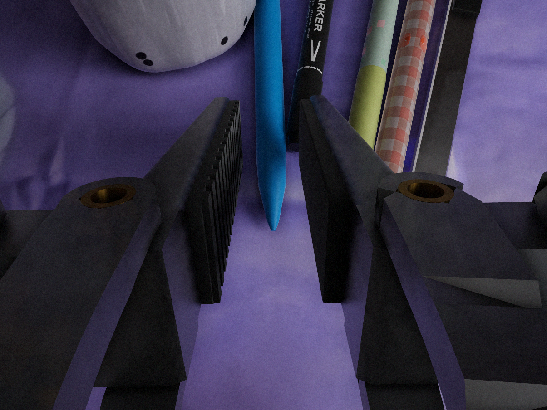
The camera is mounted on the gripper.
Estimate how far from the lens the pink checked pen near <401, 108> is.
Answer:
About 12.5cm from the camera.
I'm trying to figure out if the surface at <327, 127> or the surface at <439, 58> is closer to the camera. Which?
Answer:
It looks like the surface at <327, 127> is nearer.
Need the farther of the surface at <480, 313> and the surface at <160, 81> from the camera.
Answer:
The surface at <160, 81> is the farther one.
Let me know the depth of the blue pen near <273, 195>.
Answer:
Looks like 11.8cm.
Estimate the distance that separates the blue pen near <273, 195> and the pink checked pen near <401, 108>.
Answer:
Around 5.2cm, point to point.
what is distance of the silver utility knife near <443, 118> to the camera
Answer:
It's roughly 12.9cm from the lens.
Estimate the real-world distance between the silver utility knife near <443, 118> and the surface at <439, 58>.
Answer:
Approximately 2.5cm.
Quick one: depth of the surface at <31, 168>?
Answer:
Depth: 13.0cm.
